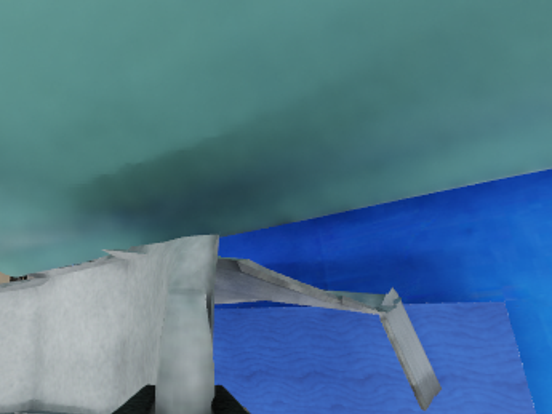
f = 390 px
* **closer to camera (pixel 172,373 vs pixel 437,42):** pixel 172,373
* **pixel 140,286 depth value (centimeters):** 16.2
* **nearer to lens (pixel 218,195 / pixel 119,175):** pixel 119,175
